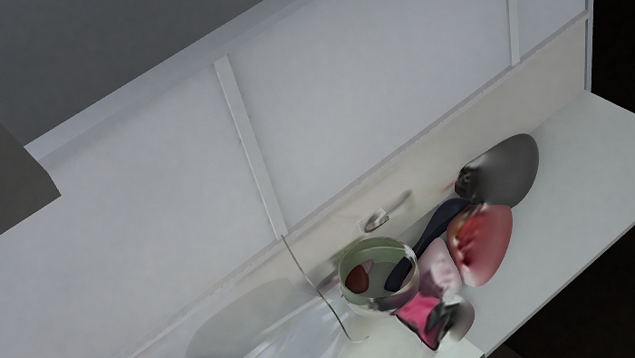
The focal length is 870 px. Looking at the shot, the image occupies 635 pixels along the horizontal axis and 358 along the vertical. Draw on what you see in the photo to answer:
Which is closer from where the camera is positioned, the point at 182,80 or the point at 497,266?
the point at 182,80

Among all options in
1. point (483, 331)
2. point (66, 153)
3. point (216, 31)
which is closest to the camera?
point (66, 153)

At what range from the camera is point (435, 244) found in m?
3.068

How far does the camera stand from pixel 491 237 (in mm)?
3054

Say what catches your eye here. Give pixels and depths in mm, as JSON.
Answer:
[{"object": "pink pouch", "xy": [432, 314], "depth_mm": 2893}, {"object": "green basin", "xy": [389, 304], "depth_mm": 2894}, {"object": "red packet", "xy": [468, 247], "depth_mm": 3043}, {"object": "pale pink cloth", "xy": [442, 274], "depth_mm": 2966}]

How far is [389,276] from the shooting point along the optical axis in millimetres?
3038

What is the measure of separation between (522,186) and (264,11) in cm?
130.9

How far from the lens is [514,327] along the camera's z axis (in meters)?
2.821

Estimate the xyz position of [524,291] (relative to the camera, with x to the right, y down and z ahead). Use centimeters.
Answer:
(70.5, 38.2, 291.5)

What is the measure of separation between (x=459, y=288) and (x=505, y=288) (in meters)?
0.157

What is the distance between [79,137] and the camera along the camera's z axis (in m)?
2.143

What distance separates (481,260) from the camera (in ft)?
9.824

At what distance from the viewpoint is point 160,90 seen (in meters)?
2.231

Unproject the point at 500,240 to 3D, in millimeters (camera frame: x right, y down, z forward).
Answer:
(648, 218, 3047)

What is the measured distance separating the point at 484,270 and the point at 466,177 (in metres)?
0.419

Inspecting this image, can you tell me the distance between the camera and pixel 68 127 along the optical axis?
2171 mm

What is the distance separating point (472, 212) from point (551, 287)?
41.9cm

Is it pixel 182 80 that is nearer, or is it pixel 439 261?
pixel 182 80
